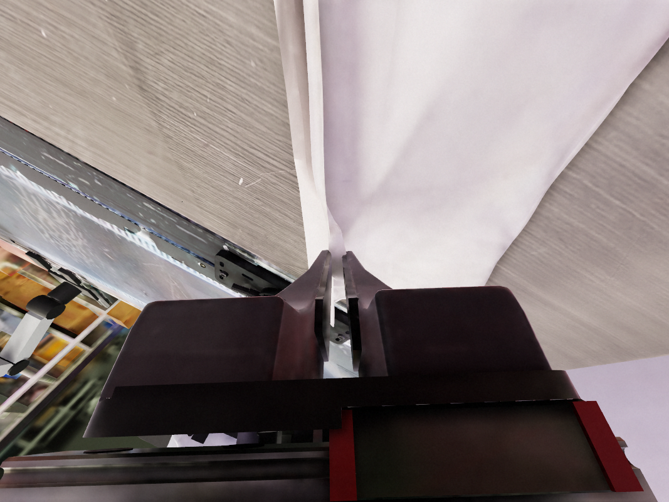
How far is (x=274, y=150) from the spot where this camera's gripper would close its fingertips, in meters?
0.09

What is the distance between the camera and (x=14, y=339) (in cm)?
71.4

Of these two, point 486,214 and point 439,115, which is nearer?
point 439,115

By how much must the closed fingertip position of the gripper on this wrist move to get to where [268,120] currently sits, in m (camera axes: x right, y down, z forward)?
(-0.045, -0.083, 0.015)

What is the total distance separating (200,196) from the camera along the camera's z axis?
0.24 m

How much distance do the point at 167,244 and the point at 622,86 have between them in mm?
417

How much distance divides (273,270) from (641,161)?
292 millimetres

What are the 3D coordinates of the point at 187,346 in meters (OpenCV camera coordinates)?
(-0.020, 0.013, 0.033)

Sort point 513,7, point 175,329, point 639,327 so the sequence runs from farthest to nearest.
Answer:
point 639,327 > point 513,7 > point 175,329

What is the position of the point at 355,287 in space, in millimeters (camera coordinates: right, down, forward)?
(8, 14, 90)

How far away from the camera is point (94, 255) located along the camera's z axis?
1.622 ft

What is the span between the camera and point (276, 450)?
0.03 metres

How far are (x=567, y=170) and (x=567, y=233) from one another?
0.140ft

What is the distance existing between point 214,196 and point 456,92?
0.691 ft

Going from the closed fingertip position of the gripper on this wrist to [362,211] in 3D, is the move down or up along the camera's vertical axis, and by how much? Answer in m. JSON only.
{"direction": "up", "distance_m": 0.026}

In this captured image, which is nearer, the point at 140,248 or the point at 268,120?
the point at 268,120

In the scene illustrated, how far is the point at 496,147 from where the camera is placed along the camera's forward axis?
11.9 cm

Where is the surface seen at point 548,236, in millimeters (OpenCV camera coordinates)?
(132, -8, 148)

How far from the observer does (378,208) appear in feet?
0.55

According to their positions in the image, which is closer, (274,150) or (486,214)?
(486,214)

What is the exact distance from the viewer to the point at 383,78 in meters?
0.12

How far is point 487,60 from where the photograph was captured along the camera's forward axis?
0.10 metres

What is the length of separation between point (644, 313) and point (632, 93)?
153mm

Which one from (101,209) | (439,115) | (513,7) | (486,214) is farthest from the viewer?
(101,209)

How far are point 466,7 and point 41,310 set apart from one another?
3.672ft

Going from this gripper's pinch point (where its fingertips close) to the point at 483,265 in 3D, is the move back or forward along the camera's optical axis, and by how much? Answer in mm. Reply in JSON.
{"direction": "forward", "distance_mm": 25}

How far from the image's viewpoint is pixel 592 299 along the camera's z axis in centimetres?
16.7
